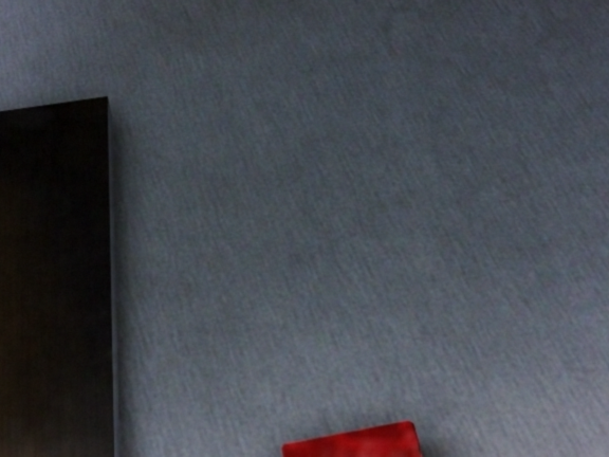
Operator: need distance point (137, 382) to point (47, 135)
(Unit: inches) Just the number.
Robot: 4.9
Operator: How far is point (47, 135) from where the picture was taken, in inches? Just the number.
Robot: 21.8
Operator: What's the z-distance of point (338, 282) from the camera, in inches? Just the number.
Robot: 19.6
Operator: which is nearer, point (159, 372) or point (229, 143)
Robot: point (159, 372)
